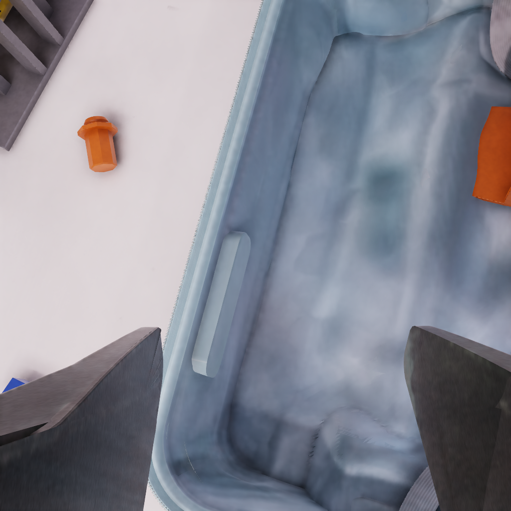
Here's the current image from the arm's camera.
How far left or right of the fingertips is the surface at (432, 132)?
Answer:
right: 0.129 m
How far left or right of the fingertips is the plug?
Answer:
left: 0.142 m
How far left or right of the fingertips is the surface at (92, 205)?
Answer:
left: 0.152 m
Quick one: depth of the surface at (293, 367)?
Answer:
0.446 m
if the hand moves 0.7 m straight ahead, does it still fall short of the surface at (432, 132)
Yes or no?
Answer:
no
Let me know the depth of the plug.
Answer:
0.516 m
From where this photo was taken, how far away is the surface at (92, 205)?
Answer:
0.530 m
